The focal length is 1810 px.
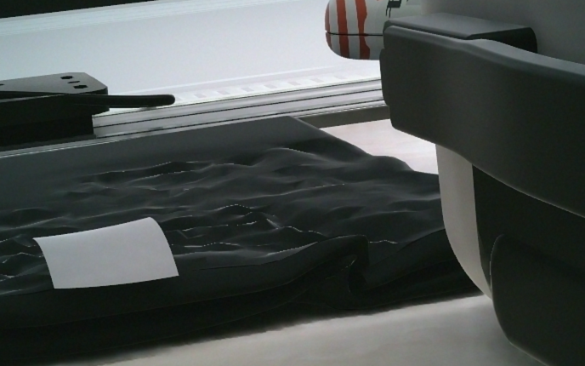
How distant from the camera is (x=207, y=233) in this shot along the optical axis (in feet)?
1.567

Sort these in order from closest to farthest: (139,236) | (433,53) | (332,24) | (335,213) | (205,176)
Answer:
1. (433,53)
2. (139,236)
3. (335,213)
4. (205,176)
5. (332,24)

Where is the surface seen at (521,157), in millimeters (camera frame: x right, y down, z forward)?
(38, -4, 297)

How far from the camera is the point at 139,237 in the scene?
0.438 m

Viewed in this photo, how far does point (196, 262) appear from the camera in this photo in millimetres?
447

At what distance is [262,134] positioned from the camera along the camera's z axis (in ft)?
2.027

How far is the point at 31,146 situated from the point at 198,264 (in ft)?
1.055

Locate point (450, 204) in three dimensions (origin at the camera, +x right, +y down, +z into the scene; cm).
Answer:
(3.4, 0.5, 39.2)

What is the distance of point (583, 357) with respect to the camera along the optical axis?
32.5 cm

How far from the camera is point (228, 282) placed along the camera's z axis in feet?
1.439

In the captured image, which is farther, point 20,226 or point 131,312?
point 20,226

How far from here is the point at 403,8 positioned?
863 millimetres

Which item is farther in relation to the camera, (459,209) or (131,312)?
(131,312)

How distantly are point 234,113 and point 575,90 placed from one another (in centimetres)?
52.1

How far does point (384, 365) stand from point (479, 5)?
0.091 metres

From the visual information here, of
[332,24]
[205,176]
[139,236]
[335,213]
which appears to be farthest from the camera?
[332,24]

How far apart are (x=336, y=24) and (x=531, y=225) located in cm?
55.9

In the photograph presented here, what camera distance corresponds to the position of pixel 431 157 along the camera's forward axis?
2.119ft

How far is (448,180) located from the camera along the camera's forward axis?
391 millimetres

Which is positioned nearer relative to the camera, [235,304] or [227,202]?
[235,304]

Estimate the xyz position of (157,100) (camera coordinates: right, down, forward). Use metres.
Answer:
(-0.056, -0.034, 0.753)

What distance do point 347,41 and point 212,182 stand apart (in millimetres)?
352

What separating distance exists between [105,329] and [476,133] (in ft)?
0.470
